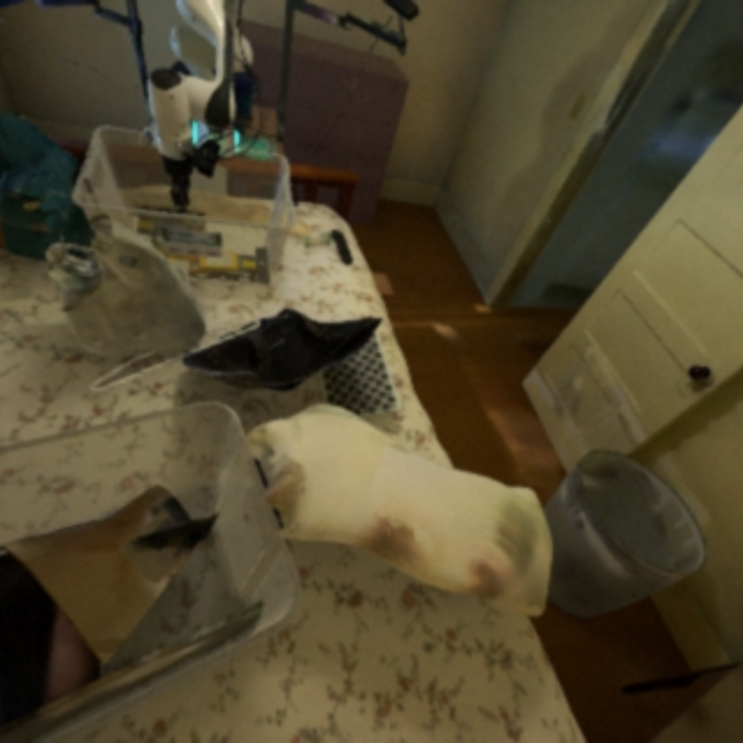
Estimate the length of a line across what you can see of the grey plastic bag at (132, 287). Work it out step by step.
Real size ~ 27.9 cm
Endpoints: (69, 324), (174, 264)
Size in pixels = sqrt((174 - 69)**2 + (324 - 264)**2) = 121 px
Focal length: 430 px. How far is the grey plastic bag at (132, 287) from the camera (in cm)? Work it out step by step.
Distance = focal length * real size / size in pixels = 430 * 27.9 / 121 = 99.1 cm
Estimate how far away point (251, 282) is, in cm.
136.3
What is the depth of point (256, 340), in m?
1.049
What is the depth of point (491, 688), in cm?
83.3
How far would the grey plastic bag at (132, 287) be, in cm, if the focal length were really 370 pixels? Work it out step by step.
Distance = focal length * real size / size in pixels = 370 * 27.9 / 121 = 85.3 cm
